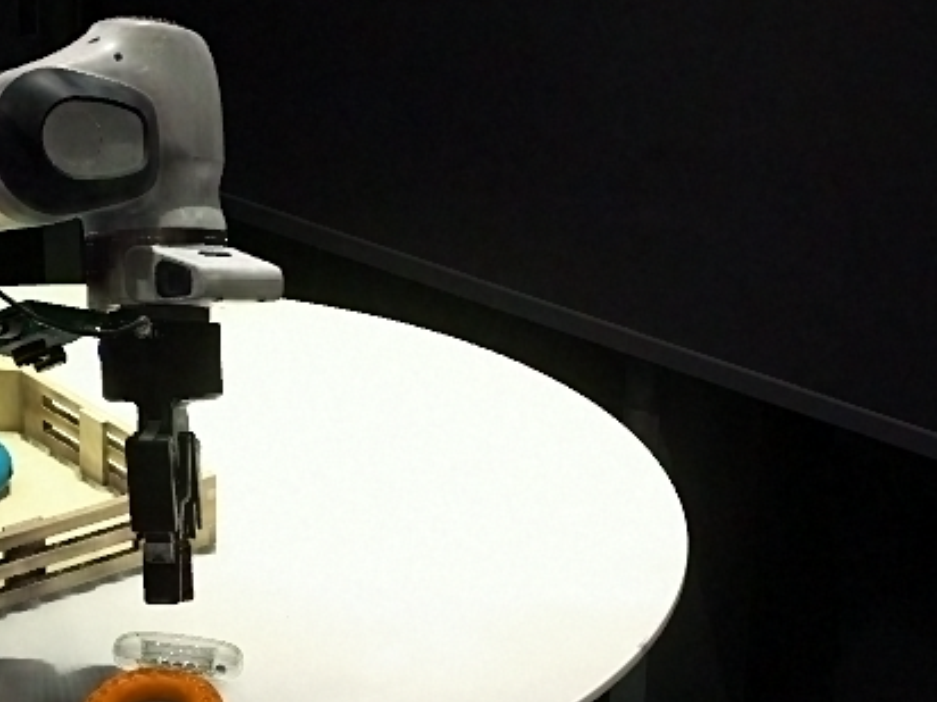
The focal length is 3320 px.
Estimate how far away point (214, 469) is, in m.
2.42
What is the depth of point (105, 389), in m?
2.04
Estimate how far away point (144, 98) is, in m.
2.00
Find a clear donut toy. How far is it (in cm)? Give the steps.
Pixel: (173, 650)
Edge pixels: (114, 646), (243, 663)
Size in the image = √((243 − 114)² + (663 − 646)²) = 130 px
True size ≈ 8.1 cm
Depth = focal length × true size / size in the image = 3320 × 8.1 / 130 = 206.9 cm
